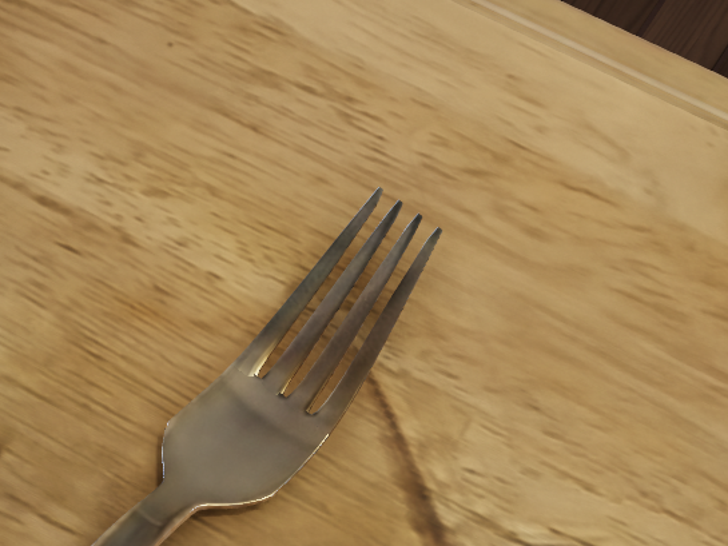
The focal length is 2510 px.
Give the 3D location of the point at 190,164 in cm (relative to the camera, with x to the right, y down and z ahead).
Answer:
(-3.8, -2.4, 55.1)

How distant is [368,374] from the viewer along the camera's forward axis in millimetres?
517

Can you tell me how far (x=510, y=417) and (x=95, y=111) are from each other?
11.8 centimetres

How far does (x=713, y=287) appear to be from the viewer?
53.5 centimetres

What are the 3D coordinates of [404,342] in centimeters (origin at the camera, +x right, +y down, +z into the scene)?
(0.8, 1.5, 52.8)

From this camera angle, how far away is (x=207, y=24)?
571mm

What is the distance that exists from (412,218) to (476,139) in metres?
0.025

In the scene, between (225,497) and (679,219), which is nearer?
(225,497)

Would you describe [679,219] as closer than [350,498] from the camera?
No

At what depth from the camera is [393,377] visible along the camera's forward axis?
0.524m

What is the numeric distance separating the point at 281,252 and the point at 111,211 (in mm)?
38

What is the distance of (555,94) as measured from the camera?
561 mm

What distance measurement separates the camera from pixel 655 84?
56.5 centimetres

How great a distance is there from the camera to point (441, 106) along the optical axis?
22.02 inches

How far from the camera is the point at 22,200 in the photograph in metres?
0.546

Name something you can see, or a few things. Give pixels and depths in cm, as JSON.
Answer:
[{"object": "silver fork", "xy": [213, 455], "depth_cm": 51.1}]

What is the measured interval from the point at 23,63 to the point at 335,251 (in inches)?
3.67

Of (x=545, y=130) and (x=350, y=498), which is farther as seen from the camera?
(x=545, y=130)
